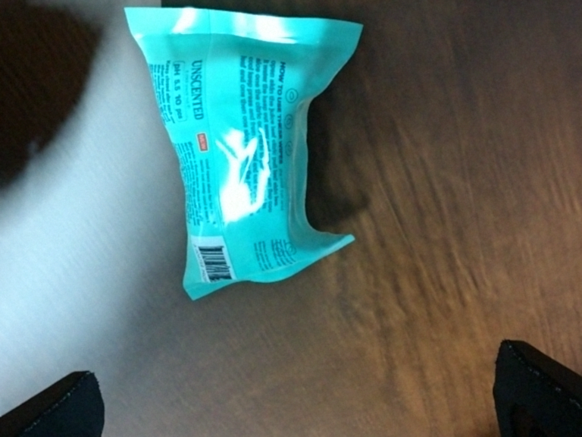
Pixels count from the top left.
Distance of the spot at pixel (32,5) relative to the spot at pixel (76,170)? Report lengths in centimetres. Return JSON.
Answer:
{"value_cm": 7.0}
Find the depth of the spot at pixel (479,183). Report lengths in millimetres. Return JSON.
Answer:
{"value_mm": 224}
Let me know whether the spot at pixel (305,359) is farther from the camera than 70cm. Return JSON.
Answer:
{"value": false}
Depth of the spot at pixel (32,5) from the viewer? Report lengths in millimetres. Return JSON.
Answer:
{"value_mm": 177}
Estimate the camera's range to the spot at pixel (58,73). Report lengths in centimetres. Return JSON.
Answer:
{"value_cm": 18.8}
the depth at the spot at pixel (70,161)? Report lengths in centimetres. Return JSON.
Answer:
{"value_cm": 20.4}
